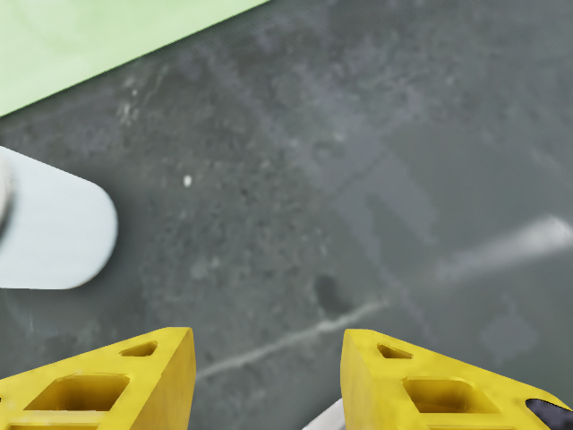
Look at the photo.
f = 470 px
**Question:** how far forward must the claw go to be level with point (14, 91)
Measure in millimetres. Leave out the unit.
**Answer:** 178

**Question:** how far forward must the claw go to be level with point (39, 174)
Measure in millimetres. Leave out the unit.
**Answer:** 87

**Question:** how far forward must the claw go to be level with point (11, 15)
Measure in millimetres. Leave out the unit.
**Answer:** 213

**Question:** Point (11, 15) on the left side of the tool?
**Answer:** Yes

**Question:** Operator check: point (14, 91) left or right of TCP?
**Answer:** left

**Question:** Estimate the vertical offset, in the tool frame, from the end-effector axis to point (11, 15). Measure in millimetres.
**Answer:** up 38

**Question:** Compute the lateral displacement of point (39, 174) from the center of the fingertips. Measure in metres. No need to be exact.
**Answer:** left 0.08

